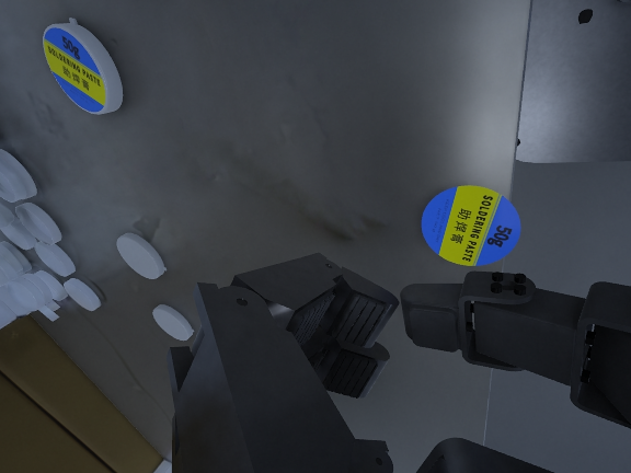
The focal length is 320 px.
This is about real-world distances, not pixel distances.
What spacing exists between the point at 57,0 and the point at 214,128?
119mm

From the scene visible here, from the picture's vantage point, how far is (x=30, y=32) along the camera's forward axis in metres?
0.237

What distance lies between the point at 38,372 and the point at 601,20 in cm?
109.4

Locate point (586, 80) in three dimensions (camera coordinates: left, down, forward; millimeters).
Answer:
(-316, -181, 336)

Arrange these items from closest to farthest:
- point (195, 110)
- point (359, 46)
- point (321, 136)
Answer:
point (359, 46) → point (321, 136) → point (195, 110)

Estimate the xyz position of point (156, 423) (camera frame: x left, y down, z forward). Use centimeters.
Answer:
(35.7, 42.9, 77.2)

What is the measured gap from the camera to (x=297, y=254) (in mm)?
232

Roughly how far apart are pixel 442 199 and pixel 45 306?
2.023 ft

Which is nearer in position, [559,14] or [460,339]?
[460,339]

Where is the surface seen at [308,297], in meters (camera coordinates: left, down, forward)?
(0.001, 0.019, 0.099)

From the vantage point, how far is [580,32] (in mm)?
319

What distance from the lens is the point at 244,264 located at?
0.268 meters

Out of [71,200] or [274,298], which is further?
[71,200]

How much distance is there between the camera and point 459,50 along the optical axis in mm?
121

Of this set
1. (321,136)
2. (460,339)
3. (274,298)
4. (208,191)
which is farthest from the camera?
(208,191)

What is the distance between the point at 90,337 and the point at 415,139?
0.673 m

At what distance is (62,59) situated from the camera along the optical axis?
0.719 feet

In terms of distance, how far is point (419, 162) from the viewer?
0.500 feet

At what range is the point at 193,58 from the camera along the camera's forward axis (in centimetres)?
18.4

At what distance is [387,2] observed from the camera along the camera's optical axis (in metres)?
0.125

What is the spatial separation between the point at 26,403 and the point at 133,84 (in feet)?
2.647

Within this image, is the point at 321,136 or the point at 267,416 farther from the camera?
the point at 321,136

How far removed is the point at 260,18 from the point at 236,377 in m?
0.159
